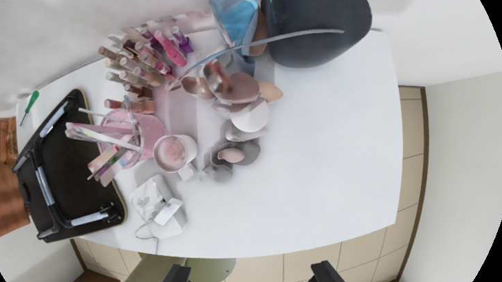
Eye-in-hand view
(1) In the left-right direction, how far is the blue plastic packet near 243,5 from the fingers (cm)? Count right as positive.
Solution: -0.3
(2) In the left-right direction, how far is the white electronic box near 155,197 from the fingers (cm)? Count right as positive.
Solution: -15.5
(3) In the left-right direction, how far is point 166,75 from the fingers (cm)? Positive means right.
Solution: -13.3
(4) In the left-right direction, how far is point 232,201 from the fingers (cm)? Count right as positive.
Solution: -2.0
(5) In the left-right direction, how far is point 213,152 from the fingers (cm)? Use signs: + is right.
Solution: -5.2
(6) How far should the end effector advance along its axis to be level with the blue plastic packet near 243,5 (cm)?
Solution: 9.5
